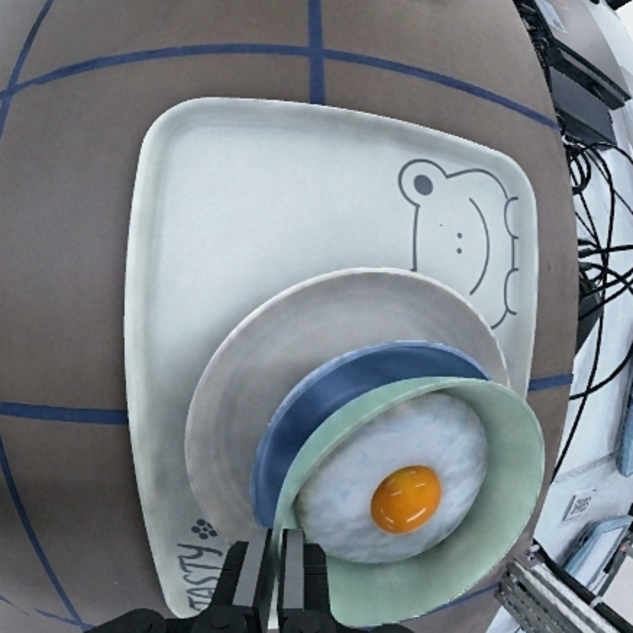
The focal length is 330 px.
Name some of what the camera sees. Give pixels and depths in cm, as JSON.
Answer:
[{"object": "light green bowl", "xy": [362, 600], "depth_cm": 11.2}]

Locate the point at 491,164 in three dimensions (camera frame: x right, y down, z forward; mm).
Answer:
(127, -110, 199)

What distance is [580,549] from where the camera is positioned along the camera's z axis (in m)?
0.363

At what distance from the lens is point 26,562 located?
0.152 meters

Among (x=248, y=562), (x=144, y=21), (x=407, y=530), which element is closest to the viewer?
(x=248, y=562)

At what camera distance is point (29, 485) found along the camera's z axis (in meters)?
0.155

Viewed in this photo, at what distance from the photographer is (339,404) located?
0.589 ft

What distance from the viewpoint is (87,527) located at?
0.166m

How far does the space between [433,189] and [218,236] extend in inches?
5.45

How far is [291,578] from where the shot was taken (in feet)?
0.227

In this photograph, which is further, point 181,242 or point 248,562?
point 181,242

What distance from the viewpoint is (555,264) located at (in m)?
0.227

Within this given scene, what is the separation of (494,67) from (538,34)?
0.897 feet

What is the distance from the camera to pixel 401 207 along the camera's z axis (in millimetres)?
193

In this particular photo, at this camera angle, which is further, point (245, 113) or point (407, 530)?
point (245, 113)

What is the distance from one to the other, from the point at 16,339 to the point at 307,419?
196mm

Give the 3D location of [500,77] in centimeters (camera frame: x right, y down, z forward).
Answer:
(16.5, -21.5, 21.0)

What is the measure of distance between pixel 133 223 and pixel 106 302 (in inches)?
1.97
